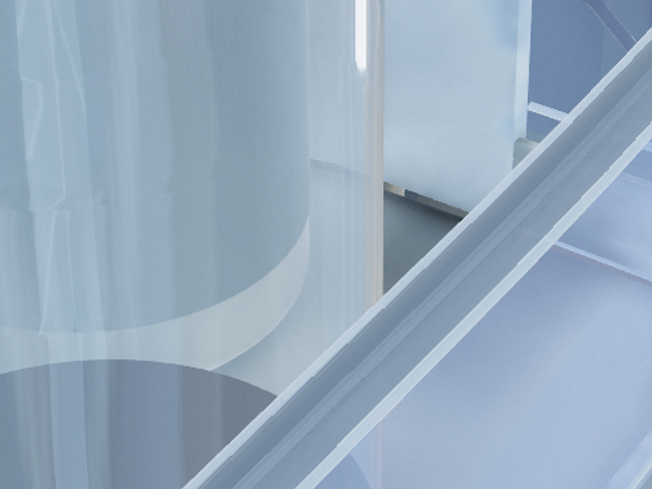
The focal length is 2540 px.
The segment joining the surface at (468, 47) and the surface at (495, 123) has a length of 0.6 in.
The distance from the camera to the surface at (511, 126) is 17.6 in.
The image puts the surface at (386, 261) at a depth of 18.0 in.
